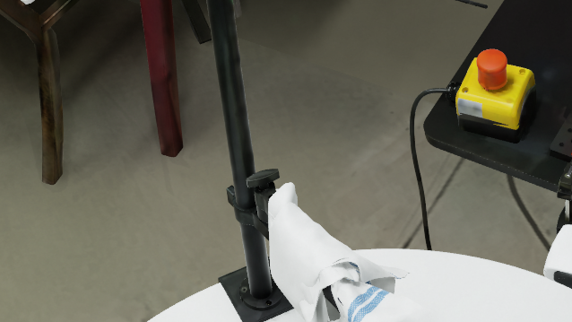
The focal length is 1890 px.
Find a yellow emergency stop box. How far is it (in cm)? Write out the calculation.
Pixel: (506, 108)
Endpoints: (447, 87), (533, 109)
Apparent span = sqrt((533 - 447)^2 + (109 - 87)^2) = 89 px
True span ≈ 11.0 cm
Distance from the camera = focal length * true span / apparent span = 1890 * 11.0 / 89 = 233.6 cm
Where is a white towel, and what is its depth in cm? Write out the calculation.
Pixel: (320, 261)
Endpoints: (304, 320), (355, 252)
Apparent span = sqrt((355 - 304)^2 + (320 - 252)^2) = 85 px
True span ≈ 9.3 cm
Distance from the camera = focal length * true span / apparent span = 1890 * 9.3 / 85 = 206.8 cm
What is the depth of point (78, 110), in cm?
350.9
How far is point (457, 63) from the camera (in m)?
3.516
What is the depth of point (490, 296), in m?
2.316
